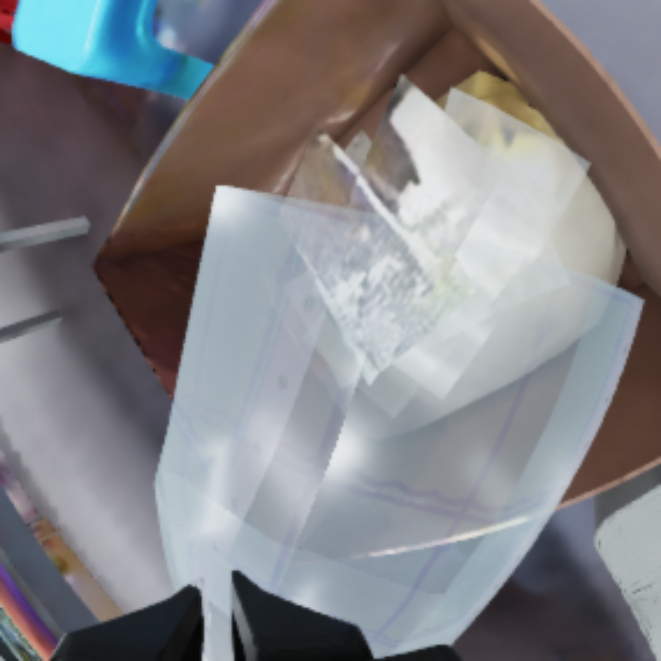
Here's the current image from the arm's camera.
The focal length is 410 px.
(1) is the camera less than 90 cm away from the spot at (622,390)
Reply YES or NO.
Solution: YES
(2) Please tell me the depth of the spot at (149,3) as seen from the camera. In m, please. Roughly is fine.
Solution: 0.37 m
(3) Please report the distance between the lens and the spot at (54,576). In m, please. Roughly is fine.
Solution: 0.52 m
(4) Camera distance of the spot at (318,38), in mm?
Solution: 362 mm
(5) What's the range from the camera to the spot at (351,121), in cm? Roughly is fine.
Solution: 63 cm
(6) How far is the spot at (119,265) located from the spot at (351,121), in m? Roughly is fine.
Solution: 0.44 m
